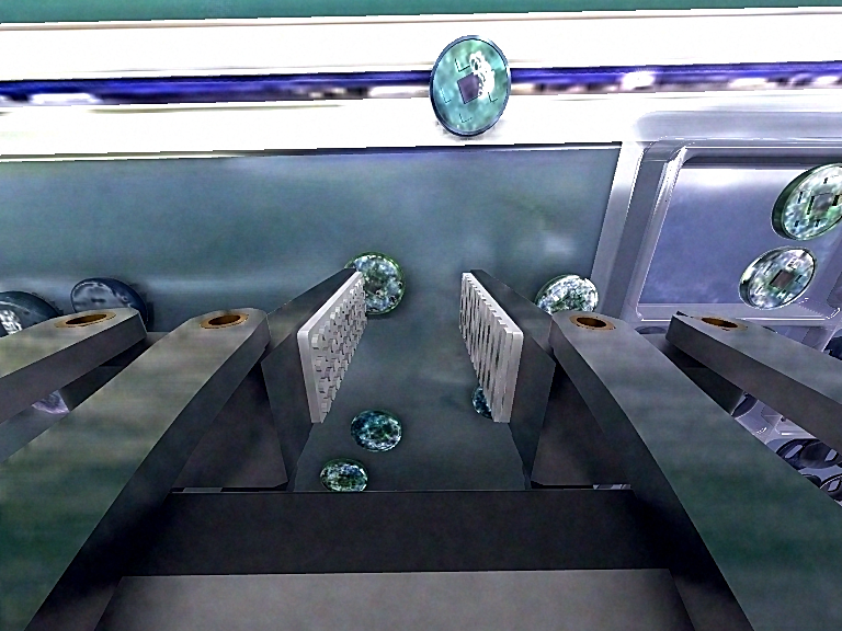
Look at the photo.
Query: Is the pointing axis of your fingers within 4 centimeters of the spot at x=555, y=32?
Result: Nope.
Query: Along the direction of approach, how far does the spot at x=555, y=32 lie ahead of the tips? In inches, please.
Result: Approximately 0.9 inches.
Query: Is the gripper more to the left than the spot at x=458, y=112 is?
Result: Yep.
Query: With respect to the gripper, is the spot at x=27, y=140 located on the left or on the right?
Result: left
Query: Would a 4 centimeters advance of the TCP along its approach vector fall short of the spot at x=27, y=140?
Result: Nope.
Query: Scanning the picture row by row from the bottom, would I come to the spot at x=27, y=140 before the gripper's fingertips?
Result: Nope.
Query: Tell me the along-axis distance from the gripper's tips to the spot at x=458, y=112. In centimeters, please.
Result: Something like 2.0 centimeters.
